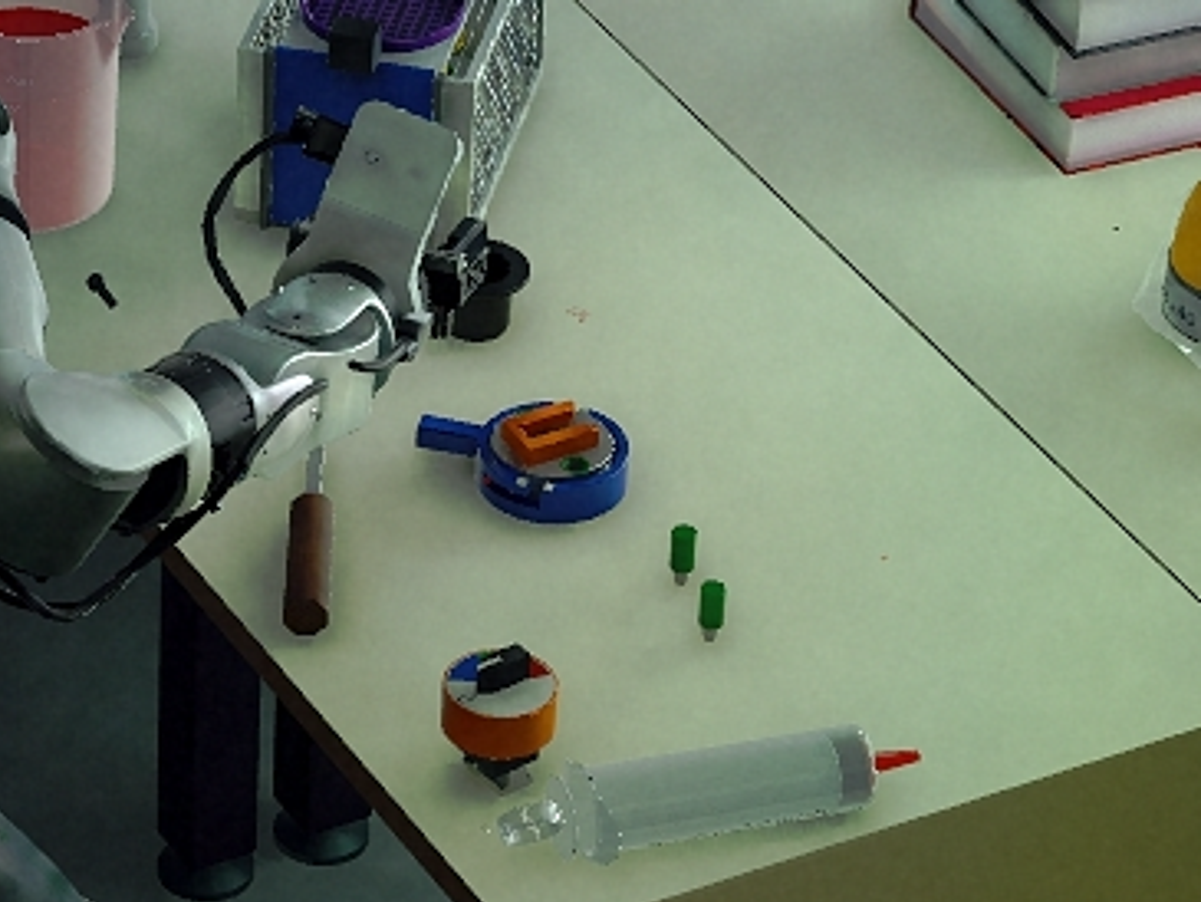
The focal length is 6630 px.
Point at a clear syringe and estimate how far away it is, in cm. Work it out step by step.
Location: (649, 808)
Endpoints: (497, 824), (877, 775)
Size in the image = √((877 − 497)² + (824 − 775)²) = 383 px
True size ≈ 16.8 cm
Distance from the camera = focal length × true size ÷ size in the image = 6630 × 16.8 ÷ 383 = 290.8 cm
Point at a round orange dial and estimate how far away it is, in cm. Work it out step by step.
Location: (488, 716)
Endpoints: (441, 719), (555, 719)
Size in the image = 555 − 441 = 114 px
True size ≈ 4.9 cm
Distance from the camera = focal length × true size ÷ size in the image = 6630 × 4.9 ÷ 114 = 285.0 cm
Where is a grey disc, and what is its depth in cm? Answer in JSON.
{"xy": [544, 436], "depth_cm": 302.9}
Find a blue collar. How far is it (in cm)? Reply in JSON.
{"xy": [462, 439], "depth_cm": 305.0}
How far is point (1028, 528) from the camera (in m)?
3.038
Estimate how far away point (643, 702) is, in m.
2.922
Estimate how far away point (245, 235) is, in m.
3.216
